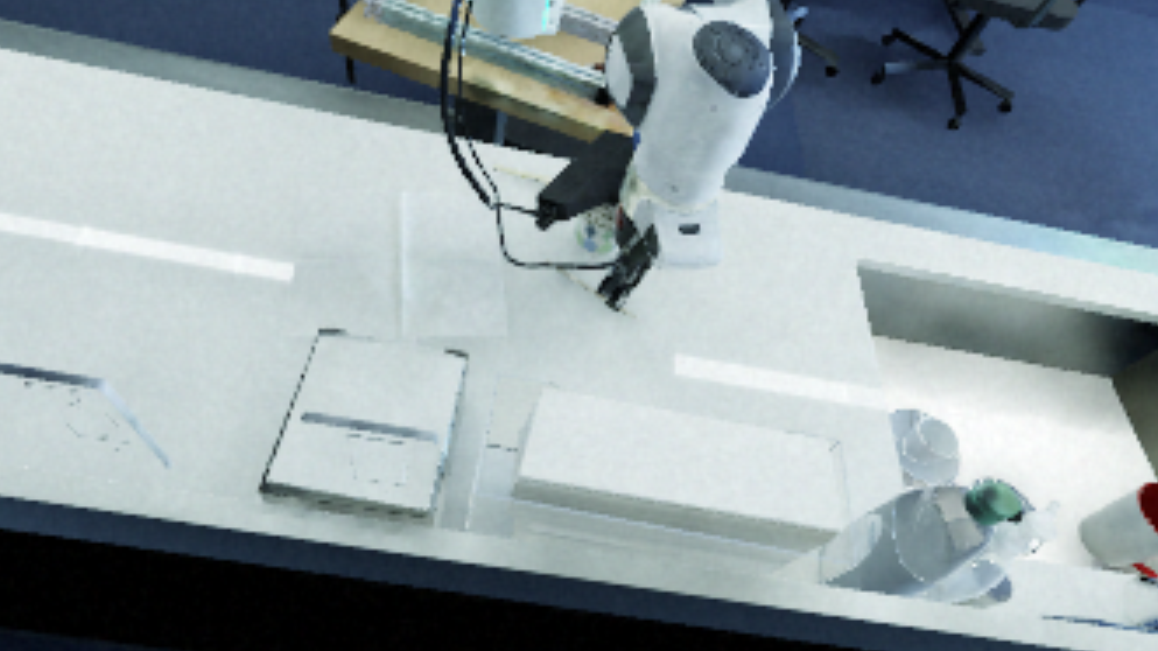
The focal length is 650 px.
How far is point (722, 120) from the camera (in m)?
0.513
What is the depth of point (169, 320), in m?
0.700
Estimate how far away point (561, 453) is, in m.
0.487
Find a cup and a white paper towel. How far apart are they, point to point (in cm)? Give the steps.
Cup: at (1138, 519), depth ≈ 84.3 cm
White paper towel: at (456, 285), depth ≈ 78.5 cm
Difference across the image ≈ 92.5 cm
Depth difference = 84.3 − 78.5 = 5.8 cm
Total distance = √(difference across the image² + depth difference²) = √(92.5² + 5.8²) = 92.7 cm
